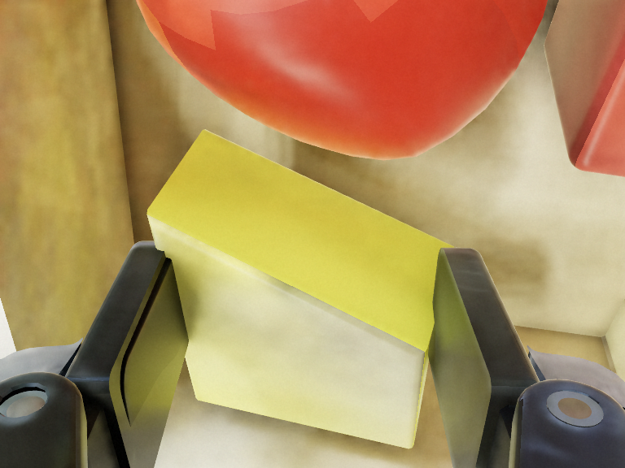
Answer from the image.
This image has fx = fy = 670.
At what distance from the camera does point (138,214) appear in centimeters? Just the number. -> 16.6
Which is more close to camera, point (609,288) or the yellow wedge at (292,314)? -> yellow wedge at (292,314)
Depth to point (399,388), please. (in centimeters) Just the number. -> 11.8
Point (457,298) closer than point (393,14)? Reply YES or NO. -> NO
